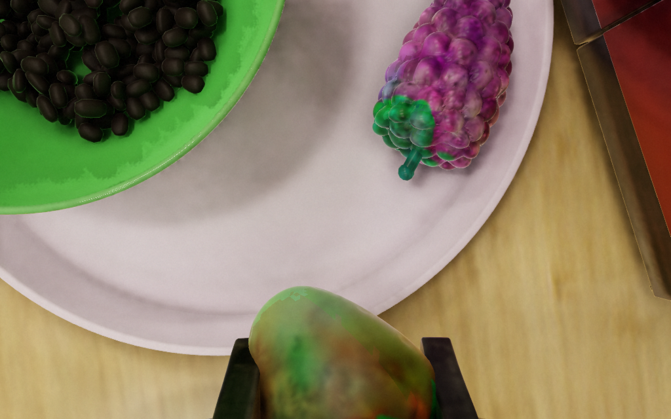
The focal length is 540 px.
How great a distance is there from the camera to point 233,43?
0.201m

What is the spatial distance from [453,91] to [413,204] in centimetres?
5.6

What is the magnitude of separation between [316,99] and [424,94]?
0.054 meters

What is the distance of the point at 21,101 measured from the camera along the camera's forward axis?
0.680 ft

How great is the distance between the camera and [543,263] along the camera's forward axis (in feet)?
0.739

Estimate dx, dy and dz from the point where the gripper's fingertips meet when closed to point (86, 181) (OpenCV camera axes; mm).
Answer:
(-81, -48, 36)

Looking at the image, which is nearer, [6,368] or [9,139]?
[9,139]

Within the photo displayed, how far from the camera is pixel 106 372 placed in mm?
221

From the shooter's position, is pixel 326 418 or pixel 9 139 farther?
pixel 9 139

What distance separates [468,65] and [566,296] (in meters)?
0.108

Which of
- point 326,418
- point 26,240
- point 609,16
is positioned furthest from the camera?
point 26,240

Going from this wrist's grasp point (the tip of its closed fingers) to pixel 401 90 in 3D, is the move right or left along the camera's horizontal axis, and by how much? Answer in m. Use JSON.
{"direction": "right", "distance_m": 0.020}

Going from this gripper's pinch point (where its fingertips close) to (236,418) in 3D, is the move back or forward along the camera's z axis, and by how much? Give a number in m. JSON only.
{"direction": "back", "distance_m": 0.032}

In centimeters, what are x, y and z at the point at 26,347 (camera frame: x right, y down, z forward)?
(-12.5, 5.6, 22.1)

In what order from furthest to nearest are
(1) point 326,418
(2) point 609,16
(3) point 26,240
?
(3) point 26,240 → (2) point 609,16 → (1) point 326,418

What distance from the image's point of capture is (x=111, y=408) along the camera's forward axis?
0.222 metres

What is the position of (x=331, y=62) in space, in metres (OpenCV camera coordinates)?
(-0.001, -0.059, 0.219)

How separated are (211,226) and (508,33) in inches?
5.24

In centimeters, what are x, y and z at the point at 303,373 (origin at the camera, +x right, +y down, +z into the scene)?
(-0.6, 3.3, 10.9)

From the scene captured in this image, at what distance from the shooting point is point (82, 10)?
19.9 cm

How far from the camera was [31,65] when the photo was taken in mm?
198

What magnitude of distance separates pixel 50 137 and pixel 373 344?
0.159m

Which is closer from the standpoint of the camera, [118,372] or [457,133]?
[457,133]

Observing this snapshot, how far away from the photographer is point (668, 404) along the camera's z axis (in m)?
0.228

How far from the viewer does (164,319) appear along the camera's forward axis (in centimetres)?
21.3

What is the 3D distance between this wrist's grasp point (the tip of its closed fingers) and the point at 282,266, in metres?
0.087

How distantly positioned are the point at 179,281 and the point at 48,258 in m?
0.052
